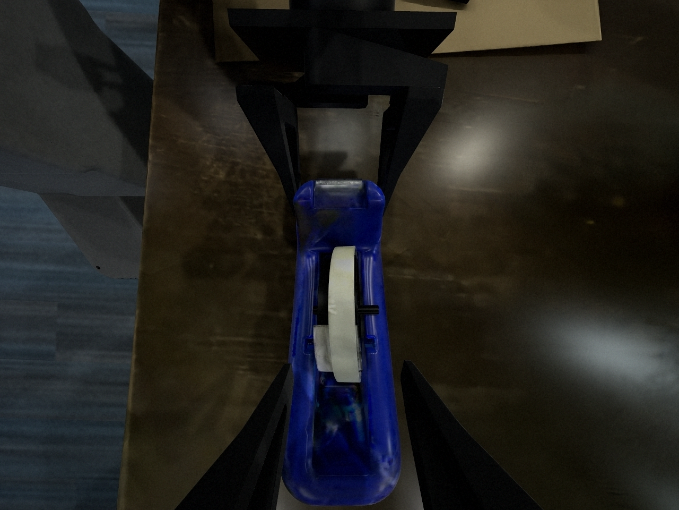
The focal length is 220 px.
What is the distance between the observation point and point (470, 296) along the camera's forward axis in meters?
0.227

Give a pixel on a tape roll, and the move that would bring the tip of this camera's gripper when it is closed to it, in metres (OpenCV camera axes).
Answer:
(344, 361), offset (-0.001, -0.003, 0.002)

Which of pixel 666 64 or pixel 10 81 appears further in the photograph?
pixel 666 64

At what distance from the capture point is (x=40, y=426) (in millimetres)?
950

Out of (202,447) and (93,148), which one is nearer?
(202,447)

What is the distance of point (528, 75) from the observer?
228 millimetres

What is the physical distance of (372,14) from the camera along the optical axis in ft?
0.325

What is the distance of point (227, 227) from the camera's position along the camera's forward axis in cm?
22.4

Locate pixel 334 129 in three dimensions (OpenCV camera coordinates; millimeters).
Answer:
(-5, -126, 225)

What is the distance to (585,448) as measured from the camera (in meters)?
0.230

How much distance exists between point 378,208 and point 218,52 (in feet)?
0.790

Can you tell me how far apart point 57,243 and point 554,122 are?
1601 millimetres

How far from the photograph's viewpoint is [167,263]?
8.78 inches

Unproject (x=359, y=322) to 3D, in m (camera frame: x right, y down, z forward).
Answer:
(0.016, 0.054, 0.178)

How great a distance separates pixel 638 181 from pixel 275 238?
0.379 metres

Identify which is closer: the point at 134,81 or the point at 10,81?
the point at 10,81

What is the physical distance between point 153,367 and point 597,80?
1.767 ft

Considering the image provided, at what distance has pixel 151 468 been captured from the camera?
223 mm
